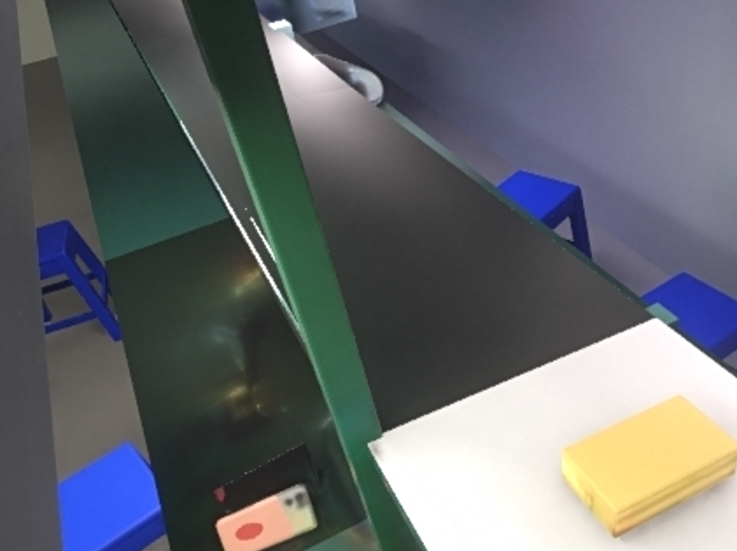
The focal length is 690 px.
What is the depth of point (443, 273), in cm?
115.0
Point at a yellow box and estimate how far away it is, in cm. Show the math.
Pixel: (622, 469)
Edges: (581, 498), (716, 425)
Size in pixels = √((716 - 581)² + (498 - 425)²) = 153 px
Real size ≈ 17.5 cm
Depth = focal length · real size / size in pixels = 690 · 17.5 / 153 = 78.9 cm
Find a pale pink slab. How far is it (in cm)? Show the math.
Pixel: (282, 513)
Edges: (220, 542), (311, 504)
Size in pixels = √((311 - 220)² + (542 - 504)²) = 99 px
Real size ≈ 17.6 cm
Depth = focal length · real size / size in pixels = 690 · 17.6 / 99 = 122.7 cm
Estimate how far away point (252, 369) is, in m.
1.690
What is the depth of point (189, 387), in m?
1.670
